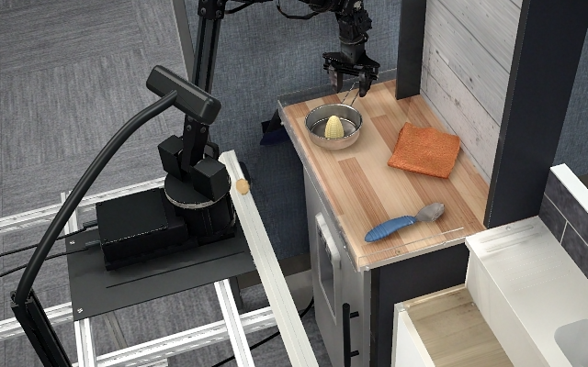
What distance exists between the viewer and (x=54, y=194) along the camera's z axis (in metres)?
2.03

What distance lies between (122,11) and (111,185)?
3.200ft

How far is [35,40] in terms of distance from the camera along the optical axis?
2629 millimetres

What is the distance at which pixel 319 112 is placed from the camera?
1.23m

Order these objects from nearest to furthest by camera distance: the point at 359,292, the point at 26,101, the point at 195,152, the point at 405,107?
1. the point at 195,152
2. the point at 359,292
3. the point at 405,107
4. the point at 26,101

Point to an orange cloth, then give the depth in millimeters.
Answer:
(411,150), 1152 millimeters

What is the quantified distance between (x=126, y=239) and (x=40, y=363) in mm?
791

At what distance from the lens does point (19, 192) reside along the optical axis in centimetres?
204.5

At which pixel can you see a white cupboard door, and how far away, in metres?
(406, 345), 1.084 metres

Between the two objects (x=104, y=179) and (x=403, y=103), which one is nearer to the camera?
(x=403, y=103)

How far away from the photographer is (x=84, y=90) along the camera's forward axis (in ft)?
7.82

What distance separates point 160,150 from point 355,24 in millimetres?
364

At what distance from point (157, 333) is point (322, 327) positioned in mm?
394

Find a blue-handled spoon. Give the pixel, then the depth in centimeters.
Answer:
[426, 211], 106.6 centimeters

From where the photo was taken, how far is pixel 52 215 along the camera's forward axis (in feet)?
3.79

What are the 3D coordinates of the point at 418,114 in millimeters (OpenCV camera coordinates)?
(214, -119, 1235)

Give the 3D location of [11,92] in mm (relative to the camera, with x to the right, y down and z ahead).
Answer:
(-945, -306, 2404)

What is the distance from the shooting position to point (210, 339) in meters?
0.98

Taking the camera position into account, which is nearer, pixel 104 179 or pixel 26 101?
pixel 104 179

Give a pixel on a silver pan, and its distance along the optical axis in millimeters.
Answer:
(322, 116), 1233 millimeters

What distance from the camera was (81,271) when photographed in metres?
1.03
